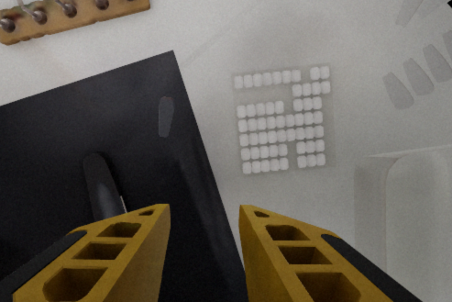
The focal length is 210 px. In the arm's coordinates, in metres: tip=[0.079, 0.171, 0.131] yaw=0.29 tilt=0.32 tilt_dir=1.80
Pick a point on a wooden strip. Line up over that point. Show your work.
Wooden strip: at (71, 10)
Spot straight below the gripper: (203, 171)
Gap right in the image ≈ -0.096 m
Gap up in the image ≈ 0.119 m
Image right, in the arm's axes = (cos(yaw), sin(yaw)) = (cos(0.29), sin(0.29)) = (0.958, 0.286)
Image up, in the arm's axes = (-sin(yaw), cos(yaw)) = (-0.286, 0.958)
Move = gap right · image right + gap up · image up = -0.096 · (0.958, 0.286) + 0.119 · (-0.286, 0.958) = (-0.126, 0.087) m
Target = tip + move = (0.079, 0.171) + (-0.126, 0.087) = (-0.047, 0.258) m
Distance to move = √((-0.126)² + 0.087²) = 0.153 m
Lined up before moving (within 0.02 m)? 0.153 ≥ 0.02, so no
